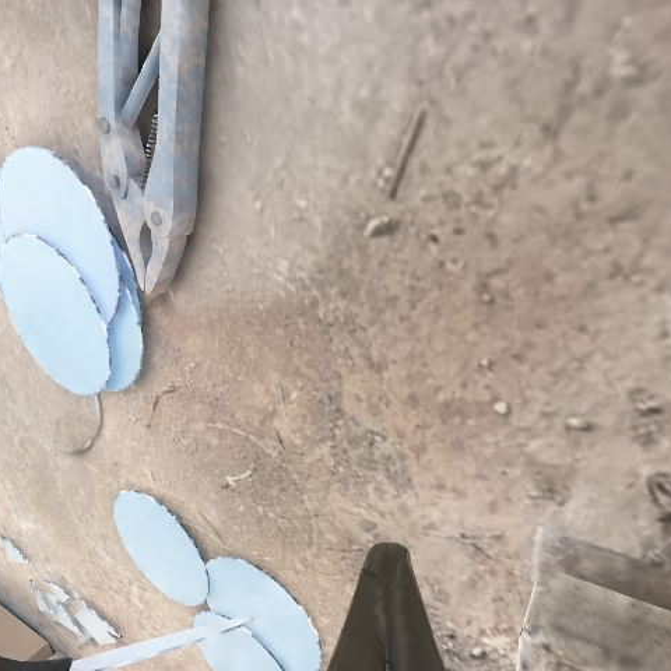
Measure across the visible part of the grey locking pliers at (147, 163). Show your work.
Physical size ≈ 12.0 cm
Edges: (143, 290), (152, 44)
Size in the image = √((152 − 143)² + (290 − 44)²) = 246 px
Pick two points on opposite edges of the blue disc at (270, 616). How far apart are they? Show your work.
Physical size ≈ 11.5 cm
Edges: (205, 565), (322, 657)
Size in the image = √((322 − 205)² + (657 − 565)²) = 149 px
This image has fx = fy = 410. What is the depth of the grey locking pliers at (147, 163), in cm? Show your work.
Distance from the camera = focal length × physical size / size in the image = 410 × 12.0 / 246 = 20.0 cm
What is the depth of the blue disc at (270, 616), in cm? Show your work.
Distance from the camera = focal length × physical size / size in the image = 410 × 11.5 / 149 = 31.6 cm
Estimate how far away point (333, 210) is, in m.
0.182
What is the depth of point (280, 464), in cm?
25.3
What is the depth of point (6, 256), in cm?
28.6
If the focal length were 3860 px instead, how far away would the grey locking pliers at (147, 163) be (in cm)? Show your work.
Distance from the camera = focal length × physical size / size in the image = 3860 × 12.0 / 246 = 188.3 cm
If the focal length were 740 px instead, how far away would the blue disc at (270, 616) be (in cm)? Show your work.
Distance from the camera = focal length × physical size / size in the image = 740 × 11.5 / 149 = 57.1 cm
